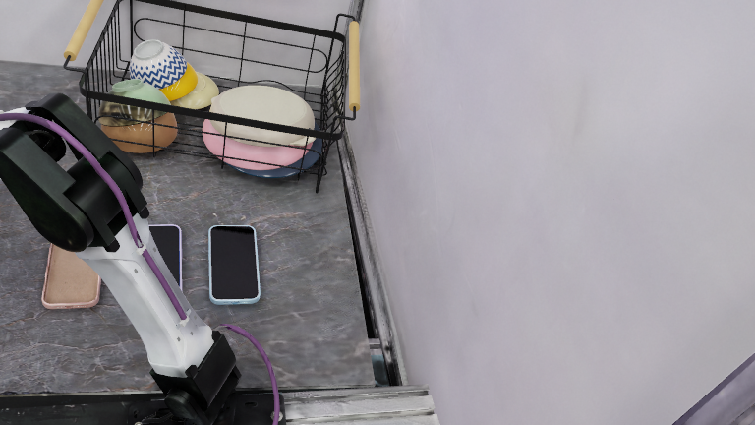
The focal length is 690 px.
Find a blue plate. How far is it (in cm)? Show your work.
Location: (284, 172)
Edges: (234, 168), (295, 174)
Span in the image = √((295 − 234)² + (174 − 168)²) = 61 px
Physical span ≈ 10.7 cm
Distance from the camera = focal length × physical span ÷ span in the image = 690 × 10.7 ÷ 61 = 121.0 cm
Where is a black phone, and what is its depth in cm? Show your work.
Location: (239, 245)
Edges: (211, 263), (256, 262)
Span in the image = √((256 − 211)² + (263 − 262)²) = 45 px
Physical span ≈ 6.9 cm
Distance from the camera = focal length × physical span ÷ span in the image = 690 × 6.9 ÷ 45 = 105.8 cm
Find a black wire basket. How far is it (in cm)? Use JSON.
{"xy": [73, 53], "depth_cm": 105.4}
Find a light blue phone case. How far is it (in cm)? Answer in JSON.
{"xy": [247, 300], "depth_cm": 103.9}
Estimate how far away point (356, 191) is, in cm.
133.3
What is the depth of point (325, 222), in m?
1.199
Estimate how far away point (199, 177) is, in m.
1.207
